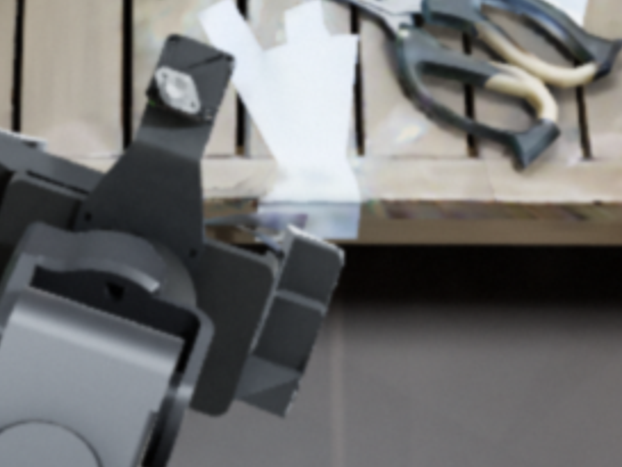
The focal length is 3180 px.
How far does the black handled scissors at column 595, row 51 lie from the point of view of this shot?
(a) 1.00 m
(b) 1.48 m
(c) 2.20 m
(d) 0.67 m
(b) 1.48 m
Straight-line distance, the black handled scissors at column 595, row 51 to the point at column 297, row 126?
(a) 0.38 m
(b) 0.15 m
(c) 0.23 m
(b) 0.15 m
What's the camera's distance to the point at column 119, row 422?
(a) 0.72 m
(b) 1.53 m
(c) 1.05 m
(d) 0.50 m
(c) 1.05 m
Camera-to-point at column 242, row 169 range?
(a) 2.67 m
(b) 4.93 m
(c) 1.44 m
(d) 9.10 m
(c) 1.44 m
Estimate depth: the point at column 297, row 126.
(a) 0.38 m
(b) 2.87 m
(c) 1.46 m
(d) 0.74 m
(c) 1.46 m
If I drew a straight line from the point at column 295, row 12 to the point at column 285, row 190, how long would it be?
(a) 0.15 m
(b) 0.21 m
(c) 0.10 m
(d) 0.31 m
(c) 0.10 m
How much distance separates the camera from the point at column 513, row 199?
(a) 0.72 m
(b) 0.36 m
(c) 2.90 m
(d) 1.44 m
(d) 1.44 m
